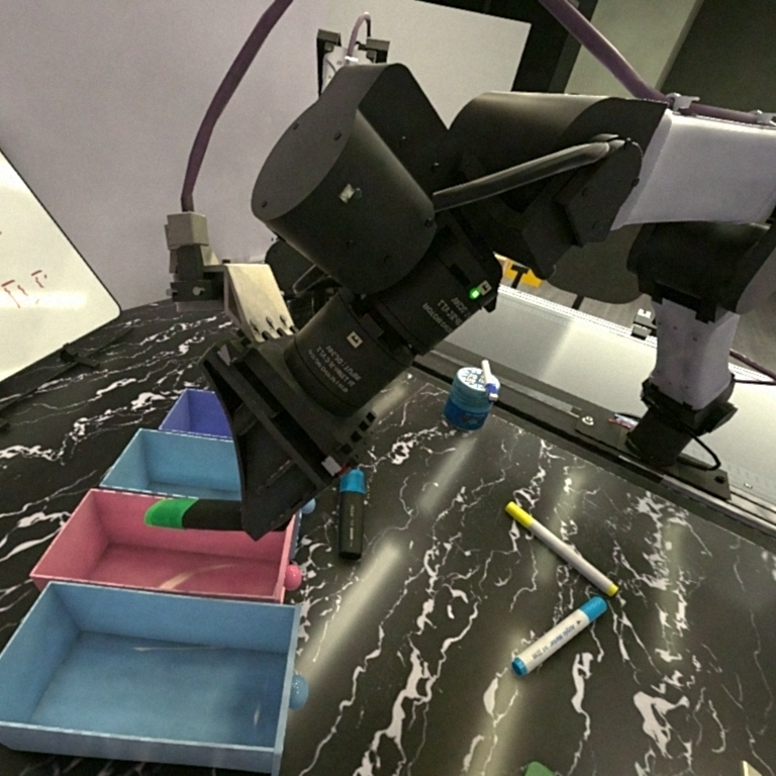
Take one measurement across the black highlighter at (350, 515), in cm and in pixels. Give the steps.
Actual span ≈ 7.4 cm
Opposite edges: (349, 559), (352, 491)
Span in pixels = sqrt((352 - 349)^2 + (559 - 491)^2) = 68 px
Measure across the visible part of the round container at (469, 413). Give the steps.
Actual span ≈ 6.0 cm
Opposite edges: (445, 404), (485, 419)
Span in pixels = sqrt((485 - 445)^2 + (419 - 404)^2) = 43 px
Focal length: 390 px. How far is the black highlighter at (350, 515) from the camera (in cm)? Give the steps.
Depth = focal length * actual span / span in pixels = 390 * 7.4 / 68 = 42.4 cm
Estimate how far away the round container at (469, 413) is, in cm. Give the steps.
Depth = focal length * actual span / span in pixels = 390 * 6.0 / 43 = 54.4 cm
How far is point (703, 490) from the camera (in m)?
0.531
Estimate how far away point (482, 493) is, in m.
0.477
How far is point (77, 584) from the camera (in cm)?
26.0
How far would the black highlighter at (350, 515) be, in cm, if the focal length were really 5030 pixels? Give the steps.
Depth = focal length * actual span / span in pixels = 5030 * 7.4 / 68 = 547.4 cm
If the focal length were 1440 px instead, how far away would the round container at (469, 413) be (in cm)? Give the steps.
Depth = focal length * actual span / span in pixels = 1440 * 6.0 / 43 = 200.9 cm
